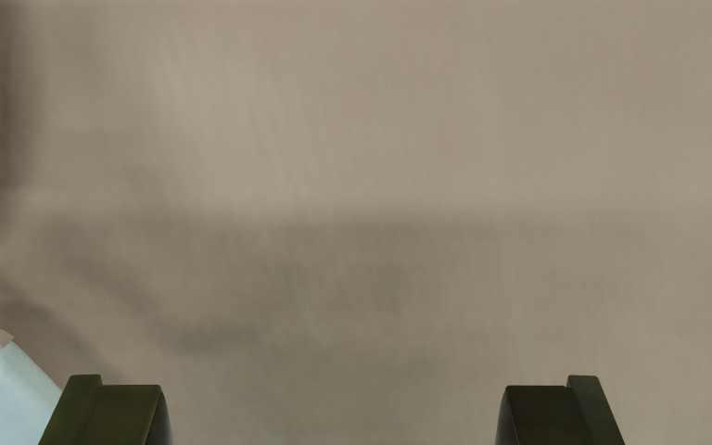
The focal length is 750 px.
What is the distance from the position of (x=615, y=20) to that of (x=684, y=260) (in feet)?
0.248

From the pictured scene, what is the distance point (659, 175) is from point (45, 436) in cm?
17.2

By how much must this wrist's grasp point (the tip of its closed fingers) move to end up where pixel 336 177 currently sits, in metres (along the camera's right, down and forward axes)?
(-0.002, -0.043, 0.082)

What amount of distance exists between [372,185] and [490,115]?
0.038 meters

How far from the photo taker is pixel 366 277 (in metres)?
0.226

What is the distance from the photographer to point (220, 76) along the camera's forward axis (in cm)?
20.1

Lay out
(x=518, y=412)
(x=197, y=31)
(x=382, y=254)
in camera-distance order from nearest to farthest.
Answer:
1. (x=518, y=412)
2. (x=197, y=31)
3. (x=382, y=254)

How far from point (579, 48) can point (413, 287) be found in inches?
3.27

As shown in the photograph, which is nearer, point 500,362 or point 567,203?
point 567,203

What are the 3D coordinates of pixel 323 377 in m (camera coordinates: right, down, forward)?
(-0.011, 0.050, 0.241)

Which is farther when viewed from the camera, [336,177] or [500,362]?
[500,362]

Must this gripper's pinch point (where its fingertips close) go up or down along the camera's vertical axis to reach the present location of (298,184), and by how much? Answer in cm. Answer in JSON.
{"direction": "up", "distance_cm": 4.1}

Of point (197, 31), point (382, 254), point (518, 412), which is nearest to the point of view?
point (518, 412)

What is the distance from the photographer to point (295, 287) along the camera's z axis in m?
0.228

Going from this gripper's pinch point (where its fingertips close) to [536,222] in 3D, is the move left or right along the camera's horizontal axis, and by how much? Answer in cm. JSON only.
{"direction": "right", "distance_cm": 5.6}

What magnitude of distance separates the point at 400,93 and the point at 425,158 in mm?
20

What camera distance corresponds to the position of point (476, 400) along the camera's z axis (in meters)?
0.245

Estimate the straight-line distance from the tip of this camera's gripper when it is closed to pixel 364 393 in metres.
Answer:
0.116

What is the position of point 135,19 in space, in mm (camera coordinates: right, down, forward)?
(-57, -52, 195)

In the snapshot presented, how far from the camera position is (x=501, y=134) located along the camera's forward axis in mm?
207

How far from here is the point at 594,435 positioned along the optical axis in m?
0.110

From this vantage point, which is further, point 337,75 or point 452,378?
point 452,378

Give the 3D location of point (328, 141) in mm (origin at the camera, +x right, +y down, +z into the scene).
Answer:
(-8, -22, 208)

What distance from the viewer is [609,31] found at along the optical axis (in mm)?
196

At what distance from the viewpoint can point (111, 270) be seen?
0.740ft

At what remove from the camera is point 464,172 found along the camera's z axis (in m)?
0.212
